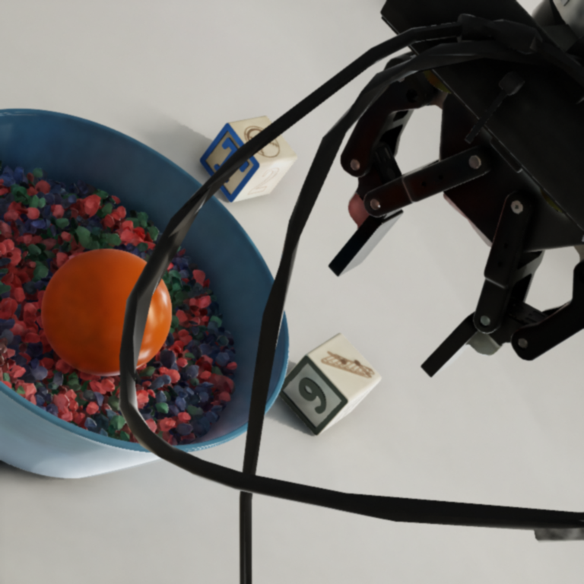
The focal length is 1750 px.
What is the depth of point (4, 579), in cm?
67.1
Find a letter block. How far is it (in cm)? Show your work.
Position in the image: (315, 391)
Edges: (295, 413), (360, 353)
Span in pixels = √((360 − 295)² + (413 − 353)²) = 88 px
Physical span ≈ 4.2 cm
Depth = focal length × physical span ÷ span in pixels = 1750 × 4.2 ÷ 88 = 83.5 cm
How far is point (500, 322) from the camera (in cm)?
74.5
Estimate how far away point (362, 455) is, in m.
0.82
